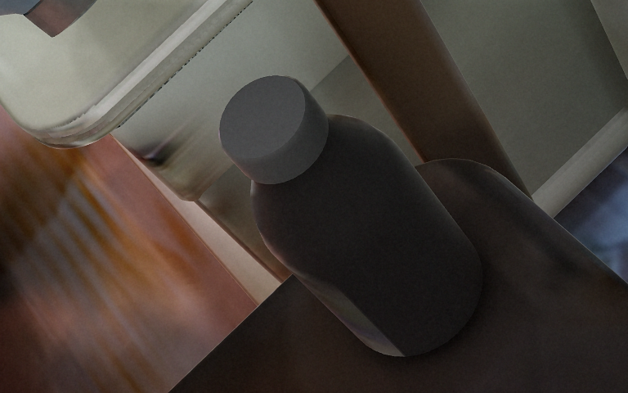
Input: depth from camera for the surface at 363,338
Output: 0.567 m
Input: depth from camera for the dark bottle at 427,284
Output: 0.533 m
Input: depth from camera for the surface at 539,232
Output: 0.577 m
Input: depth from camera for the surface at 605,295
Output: 0.550 m
